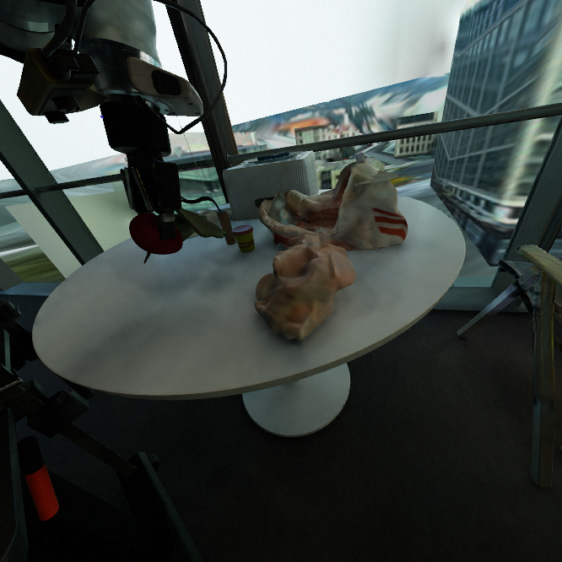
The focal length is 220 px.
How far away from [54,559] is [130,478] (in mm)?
381

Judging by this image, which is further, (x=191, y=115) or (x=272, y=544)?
(x=272, y=544)

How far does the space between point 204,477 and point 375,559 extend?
1.905 feet

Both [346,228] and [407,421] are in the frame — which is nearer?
[346,228]

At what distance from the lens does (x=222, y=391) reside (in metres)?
0.247

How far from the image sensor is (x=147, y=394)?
26.0 cm

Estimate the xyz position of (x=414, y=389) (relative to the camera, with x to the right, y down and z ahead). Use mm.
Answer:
(585, 464, 895)

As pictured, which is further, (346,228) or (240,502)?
(240,502)

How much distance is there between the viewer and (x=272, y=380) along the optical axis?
0.241 meters

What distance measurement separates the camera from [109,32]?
26.4 cm

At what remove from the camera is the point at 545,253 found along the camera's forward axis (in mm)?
621

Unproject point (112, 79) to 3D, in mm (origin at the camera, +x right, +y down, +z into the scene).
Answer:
(-191, -234, 275)

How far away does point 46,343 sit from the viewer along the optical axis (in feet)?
1.254

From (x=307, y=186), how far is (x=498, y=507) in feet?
3.611

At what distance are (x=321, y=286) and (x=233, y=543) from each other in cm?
88.2

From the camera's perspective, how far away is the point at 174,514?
678mm

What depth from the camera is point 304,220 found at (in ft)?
2.096
